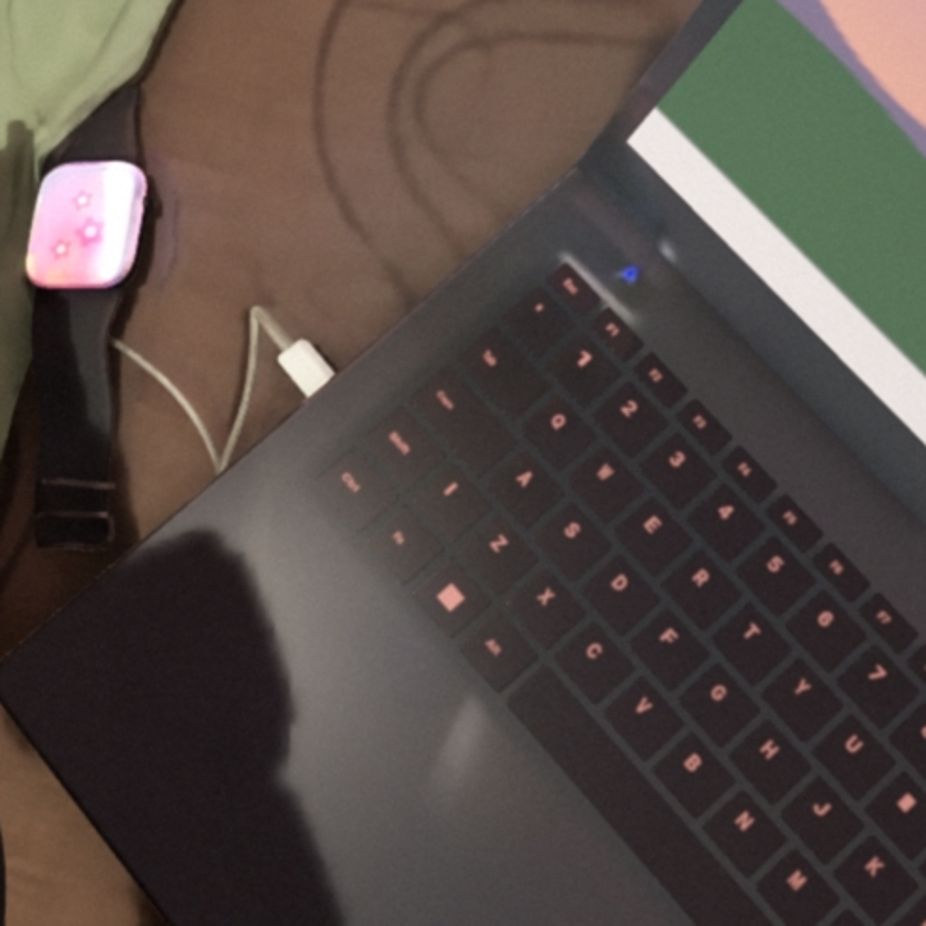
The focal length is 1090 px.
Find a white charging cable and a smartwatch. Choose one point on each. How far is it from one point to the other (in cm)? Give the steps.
White charging cable: pixel (307, 367), depth ≈ 31.9 cm
Smartwatch: pixel (93, 194), depth ≈ 34.2 cm
Gap in the image plane ≈ 8.6 cm
Depth gap = 34.2 - 31.9 = 2.3 cm
Straight-line distance = √(gap in the image plane² + depth gap²) = √(8.6² + 2.3²) = 8.9 cm
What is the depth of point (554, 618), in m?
0.30
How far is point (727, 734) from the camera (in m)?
0.29
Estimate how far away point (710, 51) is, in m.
0.26
